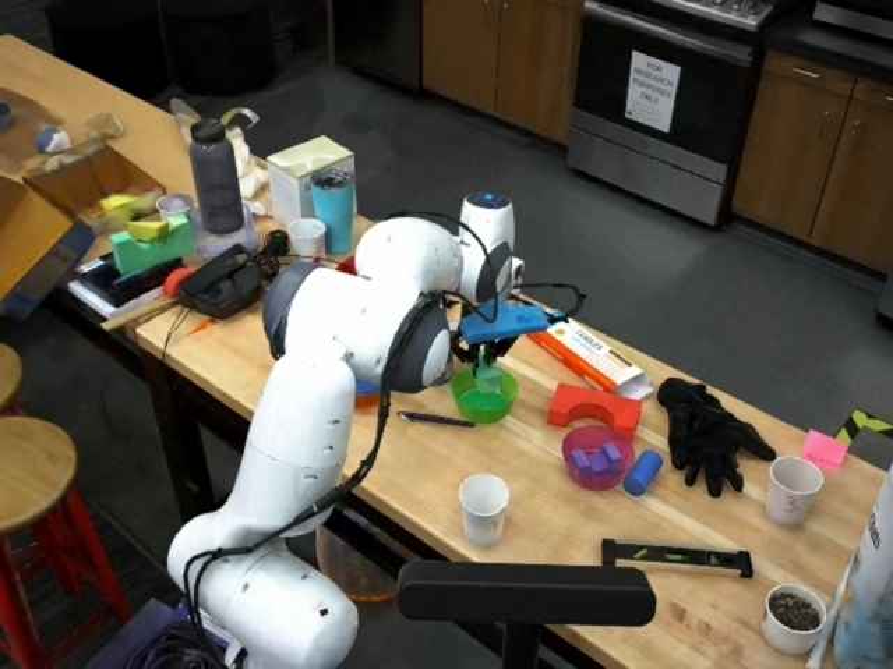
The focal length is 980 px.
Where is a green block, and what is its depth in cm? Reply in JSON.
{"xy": [487, 381], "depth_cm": 165.7}
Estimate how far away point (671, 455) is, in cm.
163.2
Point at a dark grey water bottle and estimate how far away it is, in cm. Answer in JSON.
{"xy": [207, 145], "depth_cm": 194.8}
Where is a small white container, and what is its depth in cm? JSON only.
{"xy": [801, 640], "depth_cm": 132.9}
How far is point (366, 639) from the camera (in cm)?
253.1
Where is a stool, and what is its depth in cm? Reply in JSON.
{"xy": [28, 442], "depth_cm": 211.2}
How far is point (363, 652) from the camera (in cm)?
249.9
